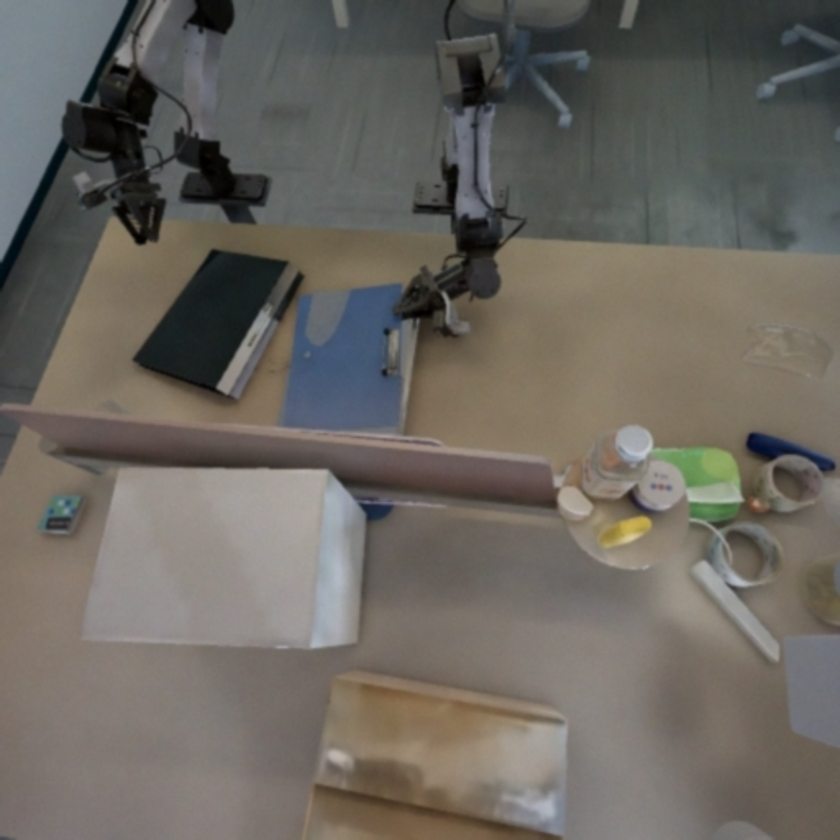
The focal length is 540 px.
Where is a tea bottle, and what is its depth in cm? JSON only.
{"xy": [606, 483], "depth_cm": 70.5}
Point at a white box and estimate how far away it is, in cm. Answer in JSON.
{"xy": [255, 548], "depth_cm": 66.6}
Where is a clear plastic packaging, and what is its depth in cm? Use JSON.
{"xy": [789, 356], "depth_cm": 99.3}
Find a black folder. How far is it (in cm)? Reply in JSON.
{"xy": [227, 315], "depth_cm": 109.9}
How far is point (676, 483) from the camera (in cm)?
74.2
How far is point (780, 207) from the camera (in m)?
2.036
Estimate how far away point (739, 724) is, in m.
0.804
